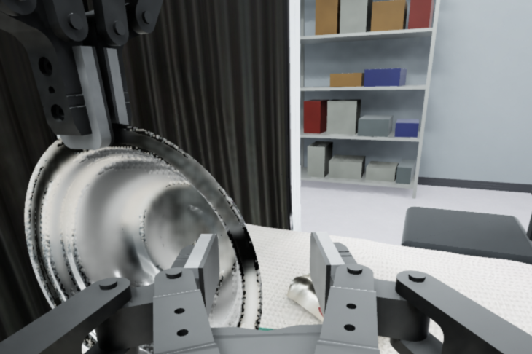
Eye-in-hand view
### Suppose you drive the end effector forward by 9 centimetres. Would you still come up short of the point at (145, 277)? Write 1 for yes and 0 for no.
0

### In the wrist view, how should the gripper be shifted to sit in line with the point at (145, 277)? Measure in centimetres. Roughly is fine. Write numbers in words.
Left: seven centimetres, down: four centimetres

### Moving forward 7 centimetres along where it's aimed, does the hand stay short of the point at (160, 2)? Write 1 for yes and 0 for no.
0

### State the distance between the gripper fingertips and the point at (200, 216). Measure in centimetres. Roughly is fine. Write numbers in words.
Six centimetres

